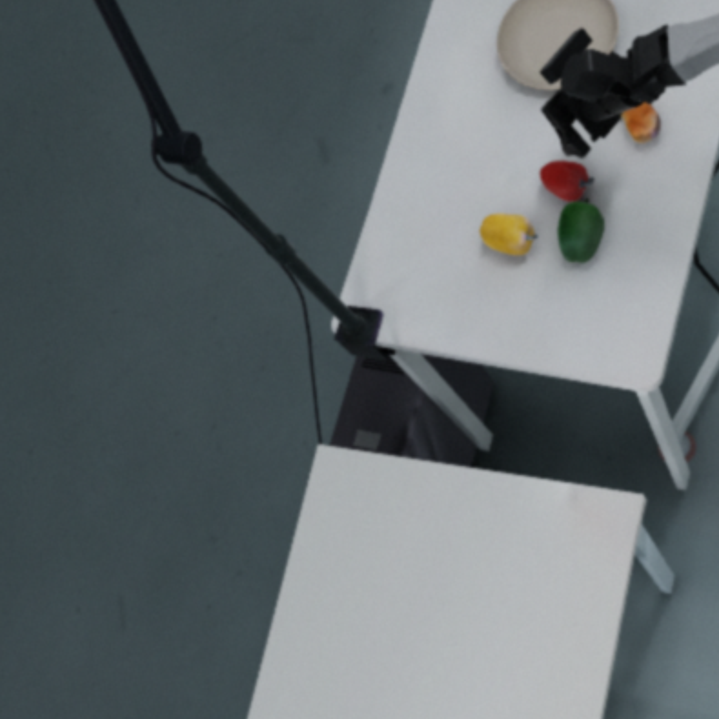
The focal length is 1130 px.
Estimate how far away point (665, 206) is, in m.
1.909
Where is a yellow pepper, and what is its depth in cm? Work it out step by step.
Pixel: (519, 239)
Edges: (479, 230), (536, 237)
Span in the image = √((536 − 479)² + (237 − 230)²) = 57 px
True span ≈ 9.9 cm
Depth = focal length × true span / span in the image = 1130 × 9.9 / 57 = 196.3 cm
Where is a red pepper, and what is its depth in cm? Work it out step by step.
Pixel: (574, 175)
Edges: (549, 162), (582, 194)
Span in the image = √((582 − 549)² + (194 − 162)²) = 46 px
True span ≈ 8.0 cm
Depth = focal length × true span / span in the image = 1130 × 8.0 / 46 = 196.5 cm
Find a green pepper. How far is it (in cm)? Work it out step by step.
Pixel: (587, 235)
Edges: (580, 202), (580, 261)
Span in the image = 261 − 202 = 59 px
True span ≈ 9.7 cm
Depth = focal length × true span / span in the image = 1130 × 9.7 / 59 = 185.8 cm
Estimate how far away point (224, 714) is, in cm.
274.8
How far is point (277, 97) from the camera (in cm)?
319.6
